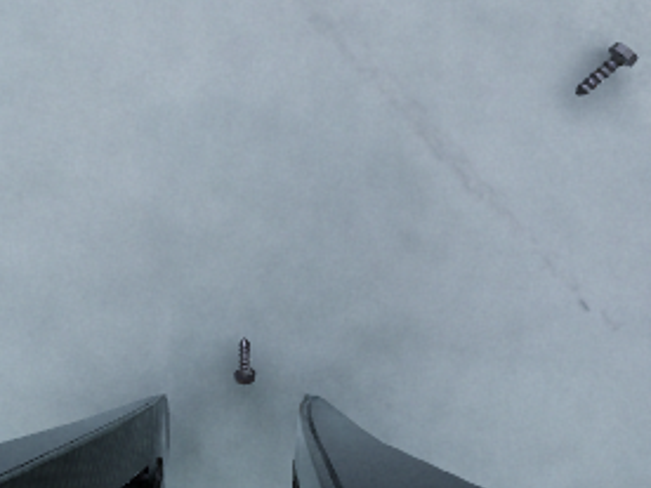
Q: Please report the distance between the lens and pixel [425, 482].
A) 3.5 inches B) 1.6 inches C) 1.1 inches D) 2.4 inches
A: B
Q: Please report the distance between the lens and pixel [338, 486].
A) 2.3 inches B) 1.1 inches C) 1.6 inches
A: C
Q: Please report the distance between the lens and pixel [12, 453].
A) 0.4 inches B) 1.8 inches C) 0.8 inches
A: B
Q: Please report the distance between the lens and pixel [371, 446].
A) 4.6 inches B) 2.1 inches
A: B
Q: Please report the distance between the lens and pixel [67, 470].
A) 0.9 inches B) 1.8 inches C) 0.5 inches D) 0.2 inches
A: B
Q: Please report the distance between the lens and pixel [133, 420].
A) 1.8 inches B) 2.5 inches
A: B
